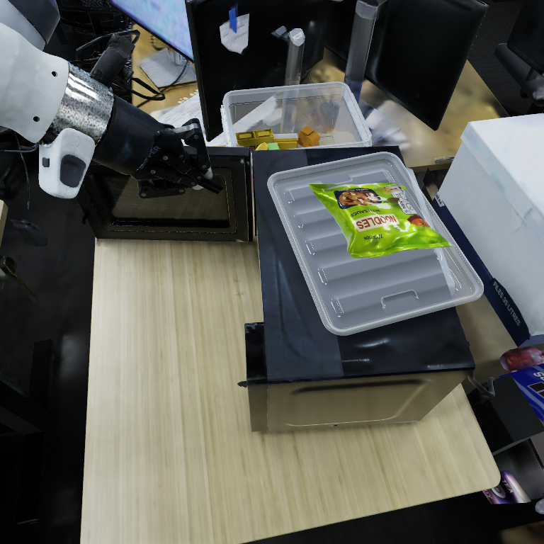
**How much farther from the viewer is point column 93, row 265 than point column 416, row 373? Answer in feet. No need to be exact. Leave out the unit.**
5

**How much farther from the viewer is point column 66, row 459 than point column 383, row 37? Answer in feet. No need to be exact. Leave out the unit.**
1

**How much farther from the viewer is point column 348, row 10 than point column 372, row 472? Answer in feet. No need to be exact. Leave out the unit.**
2

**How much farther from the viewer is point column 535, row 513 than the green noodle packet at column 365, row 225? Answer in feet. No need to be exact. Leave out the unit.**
3

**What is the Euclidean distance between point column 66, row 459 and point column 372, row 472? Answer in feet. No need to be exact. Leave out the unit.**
4

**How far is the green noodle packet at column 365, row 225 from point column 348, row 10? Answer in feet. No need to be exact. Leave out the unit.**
3

